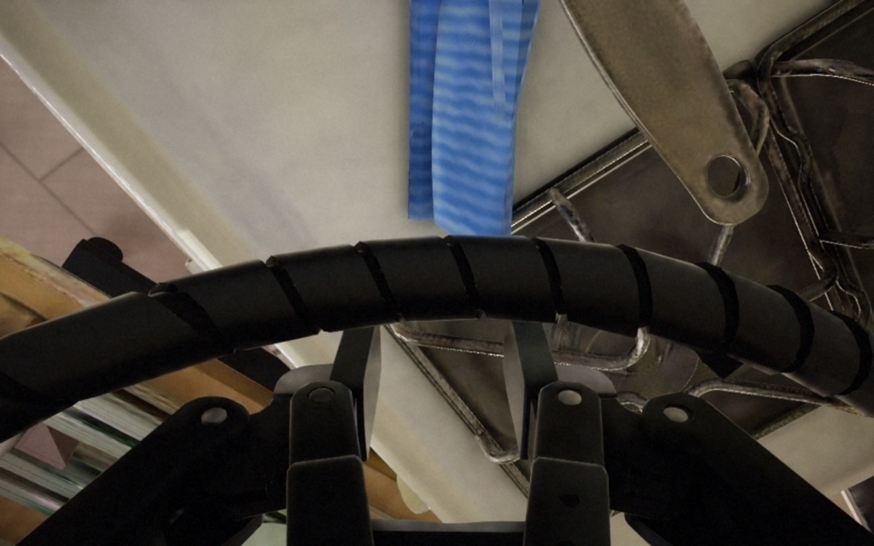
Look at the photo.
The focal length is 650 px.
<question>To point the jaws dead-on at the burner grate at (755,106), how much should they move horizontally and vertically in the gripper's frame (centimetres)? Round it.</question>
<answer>right 14cm, up 3cm</answer>
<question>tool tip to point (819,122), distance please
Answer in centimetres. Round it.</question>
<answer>28cm</answer>
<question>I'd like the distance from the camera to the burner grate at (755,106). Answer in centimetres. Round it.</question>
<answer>29cm</answer>
